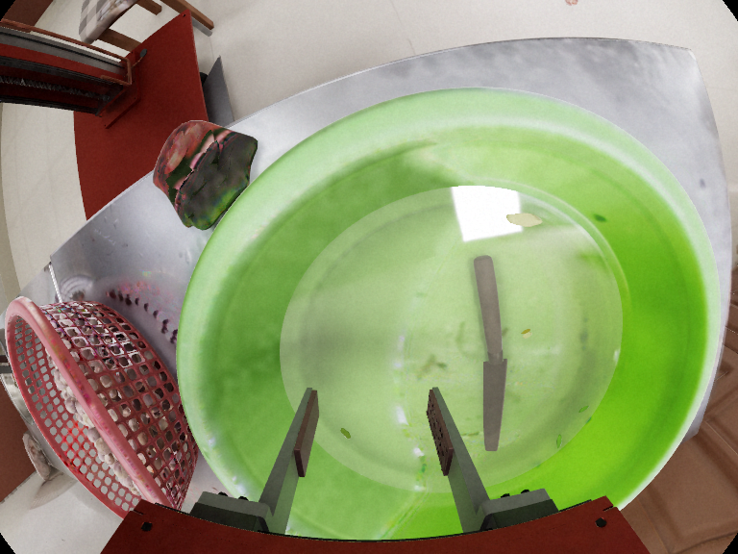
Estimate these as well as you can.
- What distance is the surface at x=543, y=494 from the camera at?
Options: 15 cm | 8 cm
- 8 cm
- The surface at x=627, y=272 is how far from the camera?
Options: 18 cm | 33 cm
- 18 cm
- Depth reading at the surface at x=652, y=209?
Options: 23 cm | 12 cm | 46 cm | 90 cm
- 12 cm
